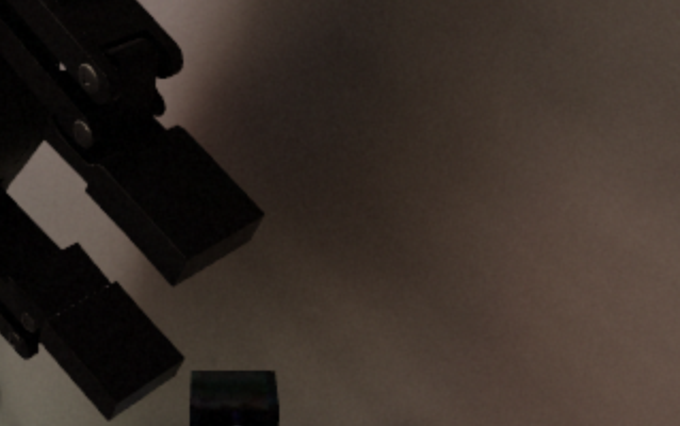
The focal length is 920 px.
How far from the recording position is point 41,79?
13.9 centimetres

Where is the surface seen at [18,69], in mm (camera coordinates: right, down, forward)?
(-51, -23, 142)

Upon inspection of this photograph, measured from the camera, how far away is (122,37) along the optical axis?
13.4cm

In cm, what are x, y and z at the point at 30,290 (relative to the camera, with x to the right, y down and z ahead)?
(-5.9, 1.5, 17.0)

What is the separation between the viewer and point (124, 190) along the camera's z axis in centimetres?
13.4

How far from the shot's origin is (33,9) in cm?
13.3

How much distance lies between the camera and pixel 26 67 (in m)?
0.140

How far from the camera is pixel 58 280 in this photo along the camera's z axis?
0.570 feet

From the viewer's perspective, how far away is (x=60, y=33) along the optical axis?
0.131 meters

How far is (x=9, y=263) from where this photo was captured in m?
0.178
